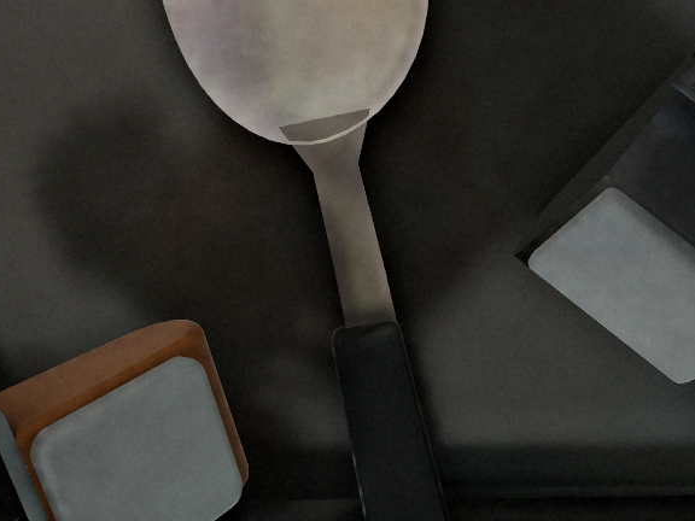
| depth to the surface at (x=677, y=41) | 0.13m |
| measured depth of the surface at (x=123, y=256) | 0.14m |
| more distant: the surface at (x=637, y=314) or the spoon at (x=321, y=87) | The spoon at (x=321, y=87) |
| 3D dist the surface at (x=677, y=41) to the spoon at (x=321, y=87) | 0.06m |
| the surface at (x=223, y=320) distance from lens | 0.14m |
| the surface at (x=693, y=491) z distance from camera | 0.16m |
| nearer the camera, the surface at (x=256, y=393) or the surface at (x=141, y=363) | The surface at (x=141, y=363) |
